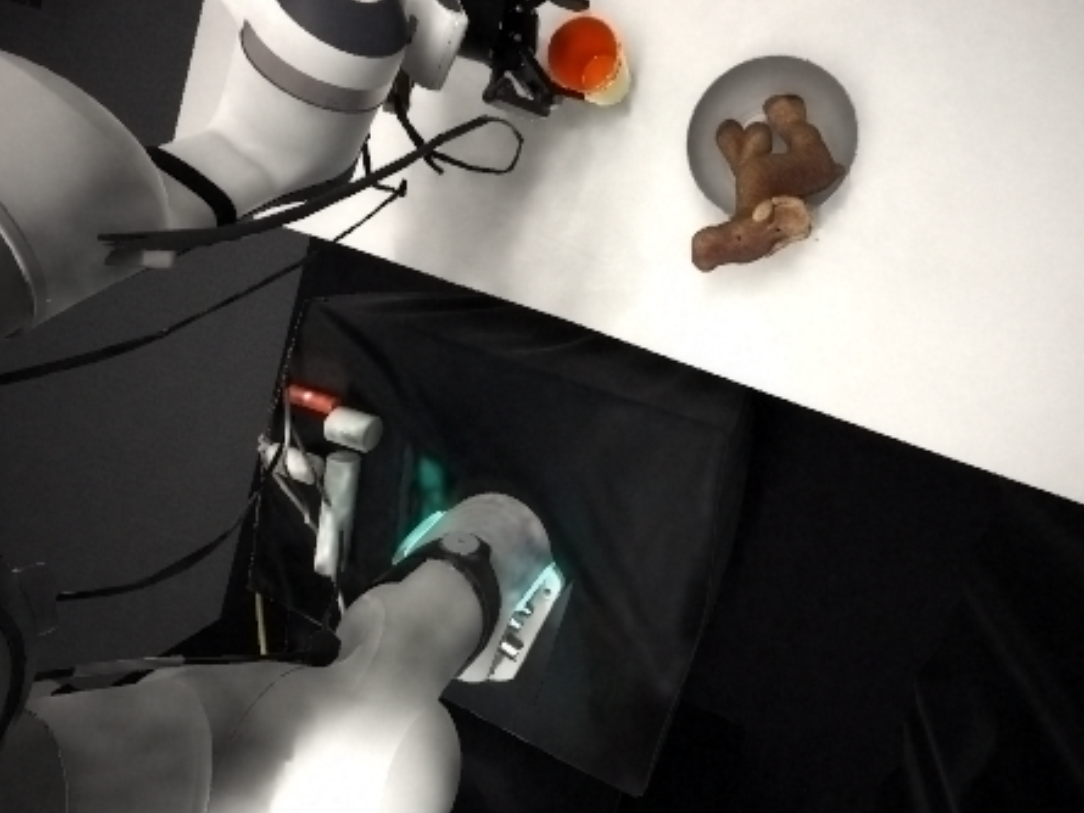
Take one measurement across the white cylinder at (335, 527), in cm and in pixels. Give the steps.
Real size ≈ 15.3 cm
Opposite edges: (329, 574), (345, 450)
Size in the image = sqrt((345 - 329)^2 + (574 - 450)^2) = 125 px
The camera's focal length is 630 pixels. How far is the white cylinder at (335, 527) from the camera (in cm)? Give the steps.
Depth = focal length * real size / size in the image = 630 * 15.3 / 125 = 77.1 cm
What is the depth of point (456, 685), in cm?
78.7
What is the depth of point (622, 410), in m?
0.72
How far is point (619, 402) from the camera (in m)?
0.72
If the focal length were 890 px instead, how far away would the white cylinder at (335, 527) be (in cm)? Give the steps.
Depth = focal length * real size / size in the image = 890 * 15.3 / 125 = 108.9 cm
